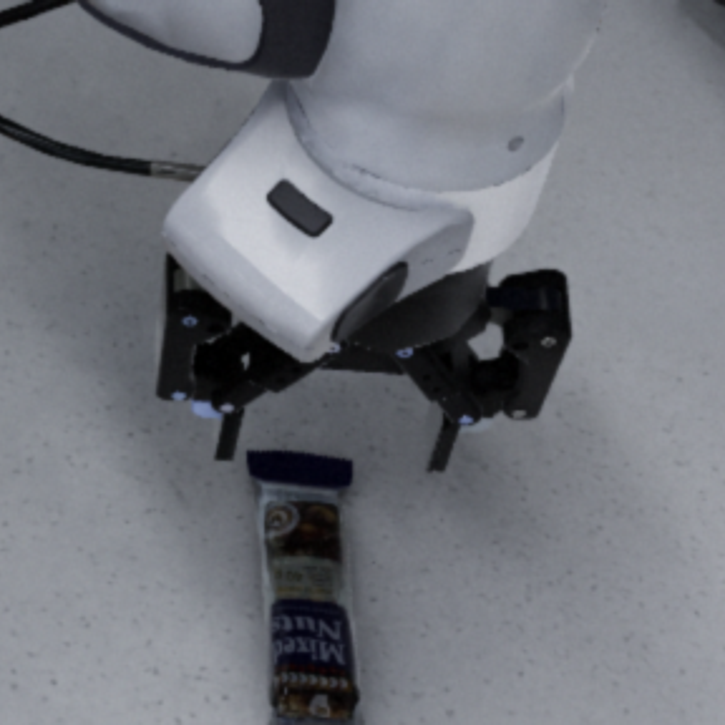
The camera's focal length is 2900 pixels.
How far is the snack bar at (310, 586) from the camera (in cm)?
116.7
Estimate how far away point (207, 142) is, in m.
1.394
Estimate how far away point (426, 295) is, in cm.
93.7
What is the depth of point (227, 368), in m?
1.032
